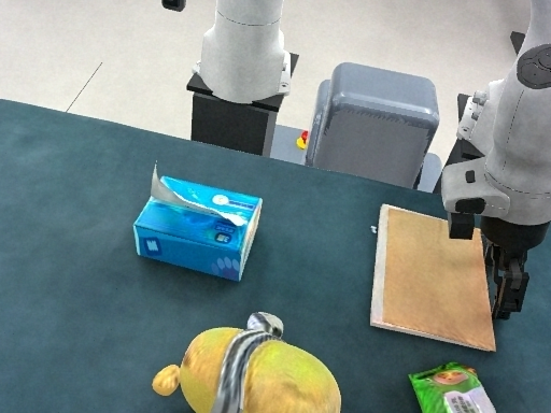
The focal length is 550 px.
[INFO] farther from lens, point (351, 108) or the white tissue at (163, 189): Point (351, 108).
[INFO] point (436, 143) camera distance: 2290 mm.
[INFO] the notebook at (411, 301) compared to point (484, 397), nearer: Point (484, 397).
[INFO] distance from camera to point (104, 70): 2323 mm.
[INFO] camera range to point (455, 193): 616 mm.
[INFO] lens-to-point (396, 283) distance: 720 mm.
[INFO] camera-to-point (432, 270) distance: 746 mm.
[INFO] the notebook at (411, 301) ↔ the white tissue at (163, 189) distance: 343 mm.
